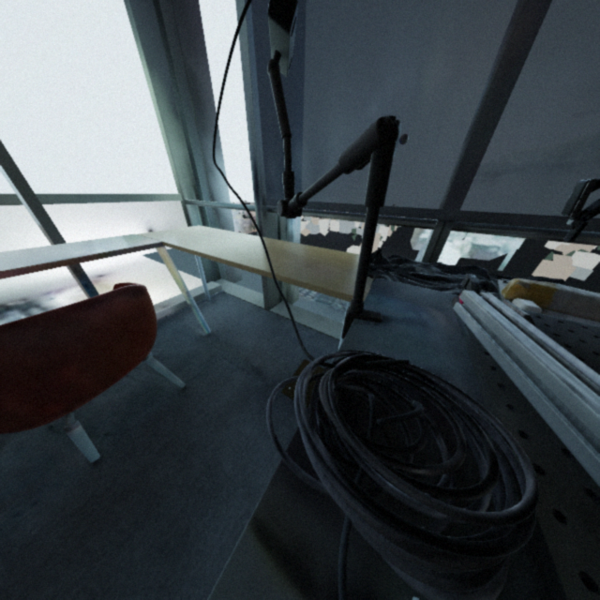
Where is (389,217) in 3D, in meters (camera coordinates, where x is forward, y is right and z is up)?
(0.873, 0.436, 0.399)

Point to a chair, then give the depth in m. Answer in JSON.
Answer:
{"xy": [115, 328], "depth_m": 0.697}

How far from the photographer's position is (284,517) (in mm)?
117

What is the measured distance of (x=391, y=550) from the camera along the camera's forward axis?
0.314ft

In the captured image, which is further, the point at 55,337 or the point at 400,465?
the point at 55,337

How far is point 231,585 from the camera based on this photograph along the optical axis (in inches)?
3.79

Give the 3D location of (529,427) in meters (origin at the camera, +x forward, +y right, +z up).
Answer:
(0.155, 0.198, -0.110)

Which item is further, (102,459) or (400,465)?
(102,459)

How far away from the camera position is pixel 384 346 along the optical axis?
0.250 m

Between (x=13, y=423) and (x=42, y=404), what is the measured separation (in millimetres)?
77

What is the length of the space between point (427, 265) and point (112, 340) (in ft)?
4.310

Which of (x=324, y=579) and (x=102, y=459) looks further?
(x=102, y=459)

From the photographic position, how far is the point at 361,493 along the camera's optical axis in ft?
0.327

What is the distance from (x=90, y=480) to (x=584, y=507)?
1.284m

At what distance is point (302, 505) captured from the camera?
0.398 ft

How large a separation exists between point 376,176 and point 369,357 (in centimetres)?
20.4

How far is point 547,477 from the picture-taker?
0.127 meters

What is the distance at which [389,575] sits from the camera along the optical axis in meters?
0.100
